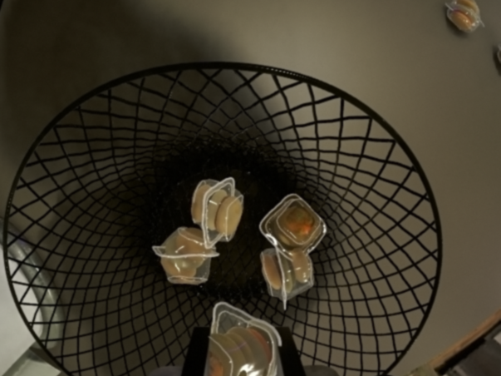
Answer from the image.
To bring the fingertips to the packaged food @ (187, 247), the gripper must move 3.3 centimeters left, 3.1 centimeters up and 5.6 centimeters forward.
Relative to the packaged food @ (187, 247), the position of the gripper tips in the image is lower.
